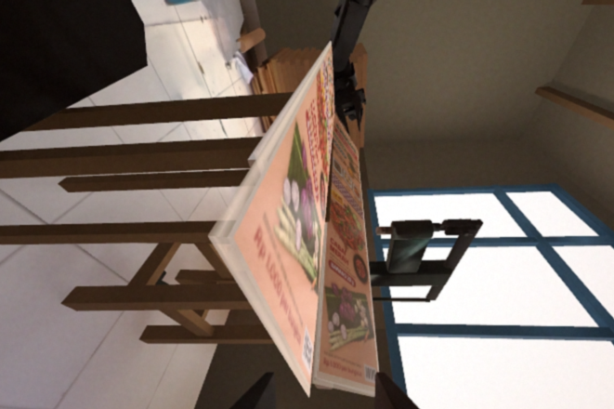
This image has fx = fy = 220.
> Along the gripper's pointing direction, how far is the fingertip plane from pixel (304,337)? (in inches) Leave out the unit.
1.5
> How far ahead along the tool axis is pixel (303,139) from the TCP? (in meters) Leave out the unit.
0.062
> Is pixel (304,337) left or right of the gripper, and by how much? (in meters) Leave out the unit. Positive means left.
0.011
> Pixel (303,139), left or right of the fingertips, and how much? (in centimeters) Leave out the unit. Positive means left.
1.3
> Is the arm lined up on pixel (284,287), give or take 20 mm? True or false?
False.
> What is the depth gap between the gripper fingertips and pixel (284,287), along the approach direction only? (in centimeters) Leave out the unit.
1.0
